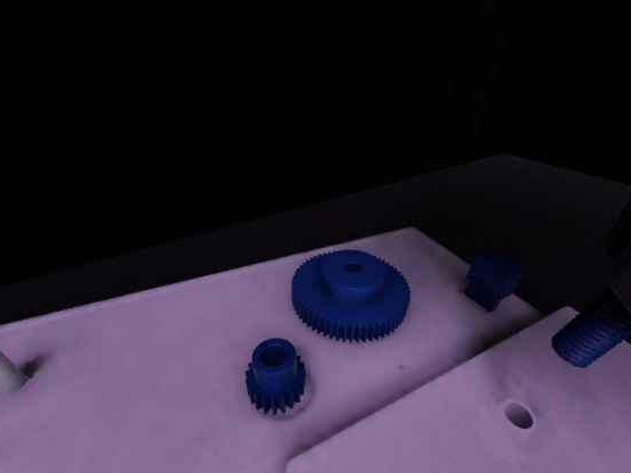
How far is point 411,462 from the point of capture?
0.073 metres

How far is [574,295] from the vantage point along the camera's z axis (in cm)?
16.8

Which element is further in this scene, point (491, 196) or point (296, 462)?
point (491, 196)

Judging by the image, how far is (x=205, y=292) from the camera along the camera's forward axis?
0.153 m

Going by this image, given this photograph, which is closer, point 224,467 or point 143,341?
point 224,467

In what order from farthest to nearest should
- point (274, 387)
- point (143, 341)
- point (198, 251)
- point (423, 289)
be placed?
point (198, 251) > point (423, 289) > point (143, 341) > point (274, 387)

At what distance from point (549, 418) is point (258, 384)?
9.9 cm

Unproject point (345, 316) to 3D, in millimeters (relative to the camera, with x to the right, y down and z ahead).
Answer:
(14, 39, 127)

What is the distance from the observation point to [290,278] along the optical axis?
6.52 inches

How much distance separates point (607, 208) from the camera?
289 mm

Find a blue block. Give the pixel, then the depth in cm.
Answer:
(488, 281), 14.1 cm

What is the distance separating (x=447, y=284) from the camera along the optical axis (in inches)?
6.44

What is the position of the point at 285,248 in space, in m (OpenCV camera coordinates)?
(-0.020, 0.012, 0.205)

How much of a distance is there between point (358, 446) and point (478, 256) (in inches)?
4.37

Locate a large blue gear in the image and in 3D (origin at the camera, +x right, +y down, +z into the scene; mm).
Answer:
[339,295], at (12, 30, 132)

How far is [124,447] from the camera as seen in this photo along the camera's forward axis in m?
0.088

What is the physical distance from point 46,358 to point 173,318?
47mm

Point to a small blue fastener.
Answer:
(606,328)

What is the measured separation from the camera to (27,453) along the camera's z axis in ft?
0.286

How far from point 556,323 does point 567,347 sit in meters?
0.089

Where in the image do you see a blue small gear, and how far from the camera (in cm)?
(283, 375), 9.2 cm
